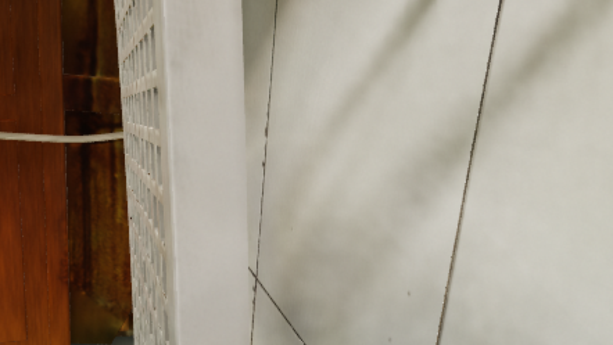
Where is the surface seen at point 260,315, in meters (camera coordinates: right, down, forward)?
(-0.068, 0.208, 0.806)

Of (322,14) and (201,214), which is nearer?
(201,214)

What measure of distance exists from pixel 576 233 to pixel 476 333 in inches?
4.23

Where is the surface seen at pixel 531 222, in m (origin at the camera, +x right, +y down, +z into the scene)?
(0.131, 0.030, 0.352)

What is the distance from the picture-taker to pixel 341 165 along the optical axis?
1.862 feet

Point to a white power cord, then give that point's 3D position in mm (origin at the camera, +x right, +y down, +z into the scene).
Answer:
(6, 135), at (-473, -60, 834)

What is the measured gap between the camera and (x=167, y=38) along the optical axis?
162 mm

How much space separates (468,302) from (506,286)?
40 millimetres

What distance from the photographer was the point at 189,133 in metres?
0.17

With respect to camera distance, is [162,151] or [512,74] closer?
[162,151]

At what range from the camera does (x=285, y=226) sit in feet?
2.33

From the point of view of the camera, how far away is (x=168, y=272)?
0.597ft

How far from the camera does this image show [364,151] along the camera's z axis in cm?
52.8

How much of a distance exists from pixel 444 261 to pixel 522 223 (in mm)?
80

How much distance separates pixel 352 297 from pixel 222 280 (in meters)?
0.39

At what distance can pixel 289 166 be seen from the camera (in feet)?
2.28

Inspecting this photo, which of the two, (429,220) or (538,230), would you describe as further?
(429,220)

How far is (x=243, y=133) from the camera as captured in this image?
0.17 meters
